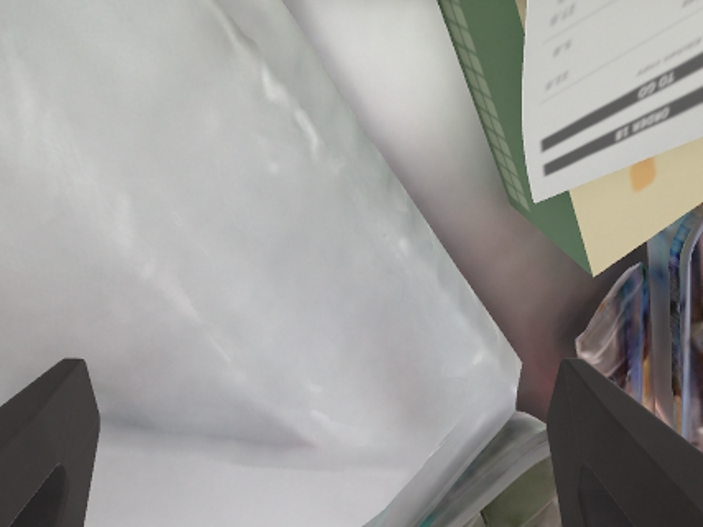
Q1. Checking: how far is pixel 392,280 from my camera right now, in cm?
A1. It's roughly 24.1 centimetres from the lens.

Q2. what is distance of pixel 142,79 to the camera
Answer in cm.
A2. Roughly 17.5 centimetres from the viewpoint.

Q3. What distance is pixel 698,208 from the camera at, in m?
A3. Estimated at 0.274 metres.

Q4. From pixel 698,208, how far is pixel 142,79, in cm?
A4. Best guess: 20.1 centimetres.

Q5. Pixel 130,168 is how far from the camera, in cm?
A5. Maybe 17.9 centimetres.

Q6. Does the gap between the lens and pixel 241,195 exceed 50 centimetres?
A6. Nope

